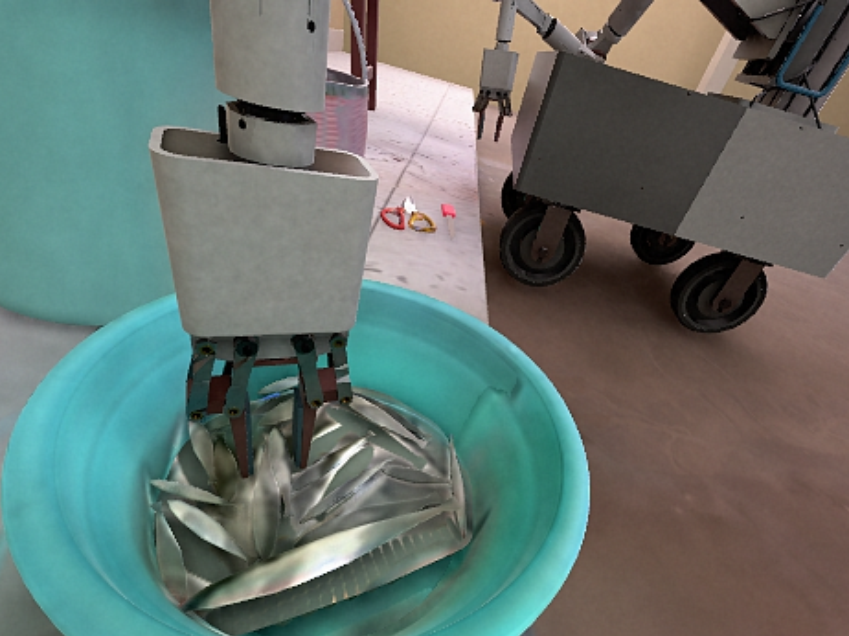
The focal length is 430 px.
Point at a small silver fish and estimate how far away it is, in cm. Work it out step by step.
Pixel: (346, 545)
Edge pixels: (182, 609), (459, 505)
Apparent size = sqrt((459 - 182)^2 + (609 - 505)^2) = 296 px
Actual size: about 17.0 cm
Distance from the camera = focal length * actual size / apparent size = 430 * 17.0 / 296 = 24.7 cm
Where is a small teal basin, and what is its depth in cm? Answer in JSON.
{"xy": [519, 462], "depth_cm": 31.3}
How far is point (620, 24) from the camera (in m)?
1.144
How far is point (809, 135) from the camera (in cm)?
62.7
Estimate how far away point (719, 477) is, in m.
0.584
